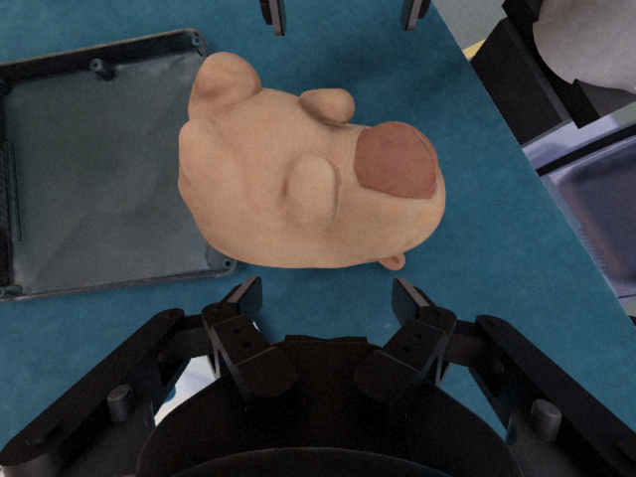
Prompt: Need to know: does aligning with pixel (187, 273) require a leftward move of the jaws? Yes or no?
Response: yes

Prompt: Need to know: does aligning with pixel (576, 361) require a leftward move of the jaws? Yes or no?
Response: no

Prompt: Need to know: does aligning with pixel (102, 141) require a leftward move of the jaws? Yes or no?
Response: yes

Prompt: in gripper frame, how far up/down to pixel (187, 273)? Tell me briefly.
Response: Move the gripper 0.028 m down.

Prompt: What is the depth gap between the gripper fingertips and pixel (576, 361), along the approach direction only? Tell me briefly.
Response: Looks like 0.069 m.

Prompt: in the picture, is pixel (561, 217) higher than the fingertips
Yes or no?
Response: Yes.

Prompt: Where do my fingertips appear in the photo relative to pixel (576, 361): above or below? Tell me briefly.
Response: In the photo, the fingertips are above pixel (576, 361).

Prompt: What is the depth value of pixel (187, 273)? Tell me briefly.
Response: Depth: 0.252 m.

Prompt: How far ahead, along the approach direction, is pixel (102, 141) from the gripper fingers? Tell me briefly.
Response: 0.135 m along the approach axis.

